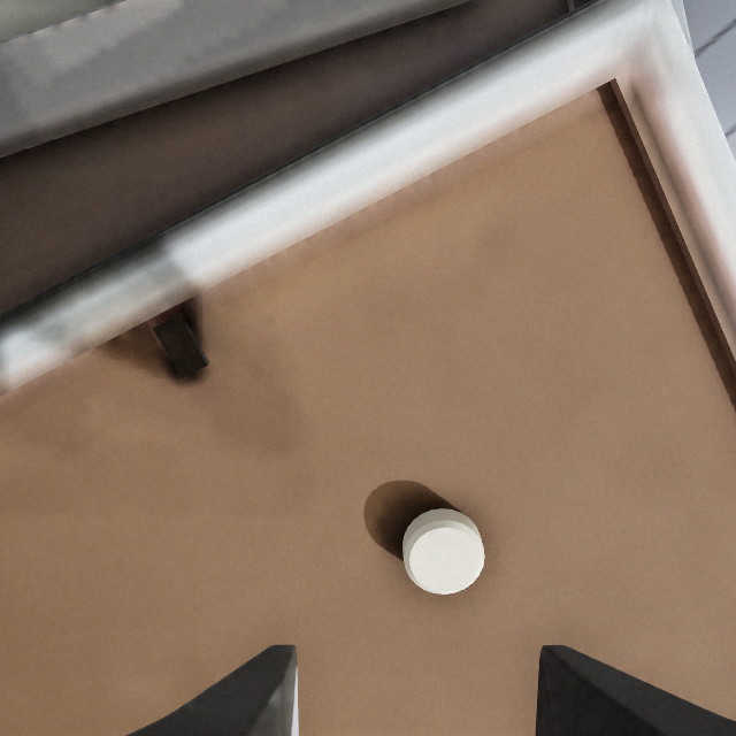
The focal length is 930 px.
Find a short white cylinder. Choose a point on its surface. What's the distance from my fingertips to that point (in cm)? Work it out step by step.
Where the fingertips would meet: at (417, 696), depth ≈ 10.4 cm
Short white cylinder: at (438, 566), depth ≈ 13.2 cm
Forward = object depth - fingertip depth = 13.2 - 10.4 = 2.8 cm
Right of the fingertips ≈ 0.5 cm
Down from the fingertips ≈ -0.9 cm
Total distance = √(forward² + right² + down²) = √(2.8² + 0.5² + (-0.9)²) = 3.0 cm
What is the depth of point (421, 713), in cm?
14.5
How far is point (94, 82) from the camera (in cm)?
14.6
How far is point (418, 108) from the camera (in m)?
0.12
